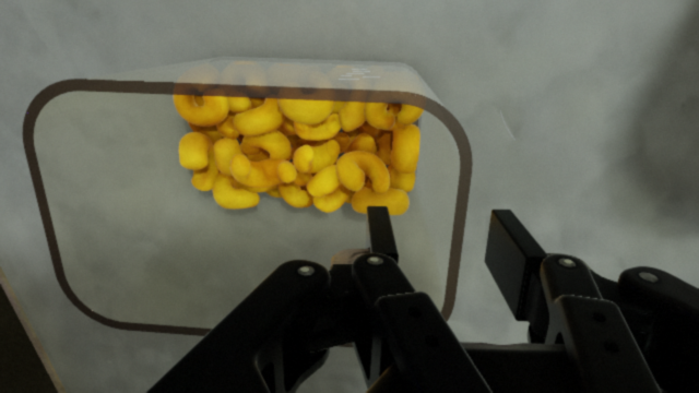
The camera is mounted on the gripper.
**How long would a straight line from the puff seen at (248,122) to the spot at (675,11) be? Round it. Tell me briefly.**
That's roughly 25 centimetres.

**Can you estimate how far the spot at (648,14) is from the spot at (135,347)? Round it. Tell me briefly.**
They're about 44 centimetres apart.

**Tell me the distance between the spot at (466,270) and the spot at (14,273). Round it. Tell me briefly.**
36 centimetres

